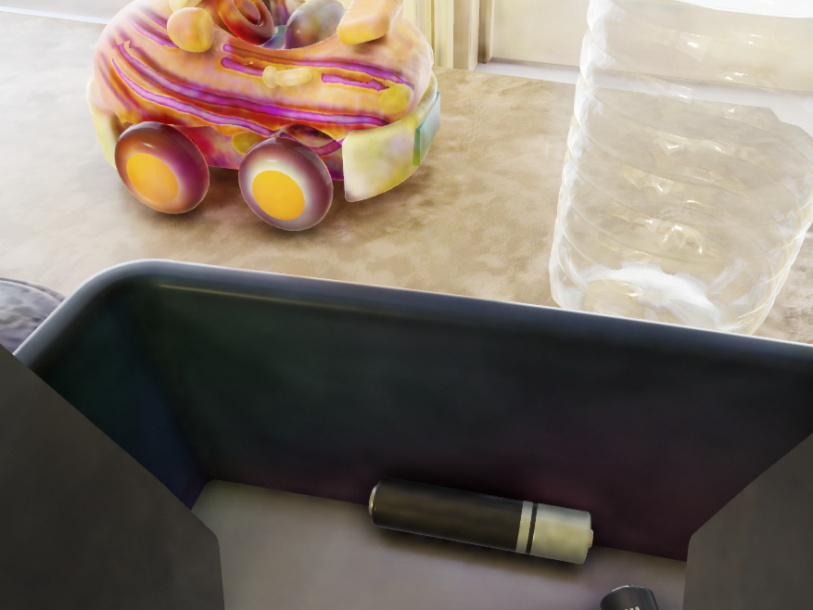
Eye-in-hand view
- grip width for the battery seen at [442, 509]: 0.010 m
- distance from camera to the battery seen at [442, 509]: 0.133 m
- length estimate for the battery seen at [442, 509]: 0.044 m
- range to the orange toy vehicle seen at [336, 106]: 0.209 m
